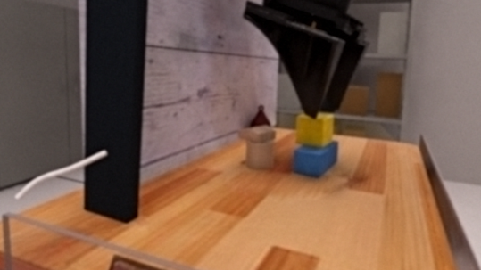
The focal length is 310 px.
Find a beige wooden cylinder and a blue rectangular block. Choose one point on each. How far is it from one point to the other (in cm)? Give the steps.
Beige wooden cylinder: pixel (255, 159), depth: about 33.1 cm
Blue rectangular block: pixel (325, 158), depth: about 32.1 cm
Gap in the image plane: about 7.2 cm
Depth gap = 33.1 - 32.1 = 1.0 cm
Total distance = sqrt(gap in the image plane^2 + depth gap^2) = sqrt(7.2^2 + 1.0^2) = 7.3 cm
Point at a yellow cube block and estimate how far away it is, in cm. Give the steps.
Location: (307, 128)
Edge pixels: (296, 129), (332, 131)
Apparent size = sqrt((332 - 296)^2 + (131 - 129)^2) = 36 px
True size: about 4.2 cm
Distance = focal length * true size / apparent size = 310 * 4.2 / 36 = 36.2 cm
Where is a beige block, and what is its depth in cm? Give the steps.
Location: (261, 132)
Edge pixels: (239, 138), (275, 131)
Apparent size = sqrt((275 - 239)^2 + (138 - 131)^2) = 37 px
True size: about 4.0 cm
Distance = focal length * true size / apparent size = 310 * 4.0 / 37 = 33.5 cm
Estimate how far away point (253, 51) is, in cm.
47.2
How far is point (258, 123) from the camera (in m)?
0.461
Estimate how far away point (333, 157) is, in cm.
34.8
